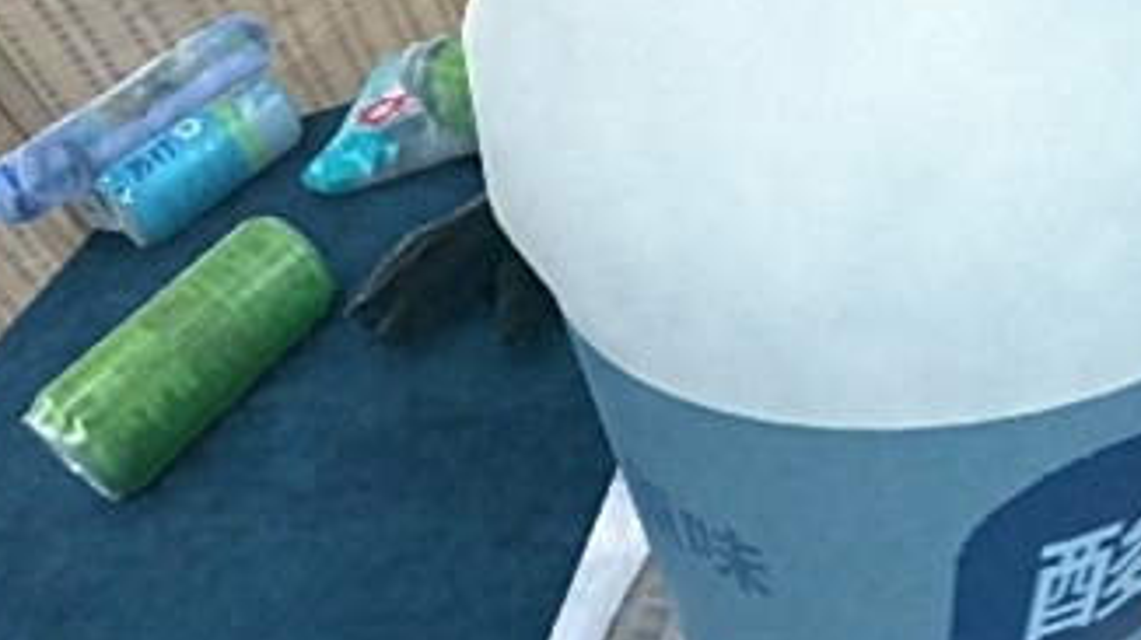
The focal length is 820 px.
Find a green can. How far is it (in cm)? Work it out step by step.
Position in the image: (187, 333)
Opposite edges: (65, 461), (311, 245)
Size in pixels = √((311 − 65)² + (461 − 245)²) = 327 px
True size ≈ 14.3 cm
Distance from the camera = focal length × true size ÷ size in pixels = 820 × 14.3 ÷ 327 = 35.9 cm
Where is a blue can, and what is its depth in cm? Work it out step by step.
Position in the image: (145, 190)
Opposite edges: (114, 219), (286, 96)
Size in pixels = √((286 − 114)² + (219 − 96)²) = 211 px
True size ≈ 14.8 cm
Distance from the camera = focal length × true size ÷ size in pixels = 820 × 14.8 ÷ 211 = 57.5 cm
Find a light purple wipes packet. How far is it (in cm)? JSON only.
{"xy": [43, 176], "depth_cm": 51.4}
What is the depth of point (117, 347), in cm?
35.2
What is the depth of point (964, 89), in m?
0.038
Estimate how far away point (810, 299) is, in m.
0.047
